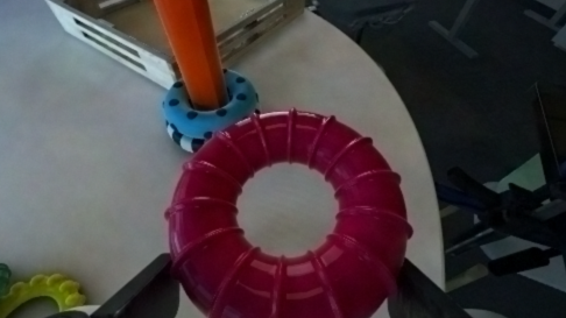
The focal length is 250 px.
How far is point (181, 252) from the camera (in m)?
0.08
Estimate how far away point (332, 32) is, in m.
0.44
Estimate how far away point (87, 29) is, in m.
0.36
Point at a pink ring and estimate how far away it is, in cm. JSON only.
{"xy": [206, 234], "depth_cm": 8.4}
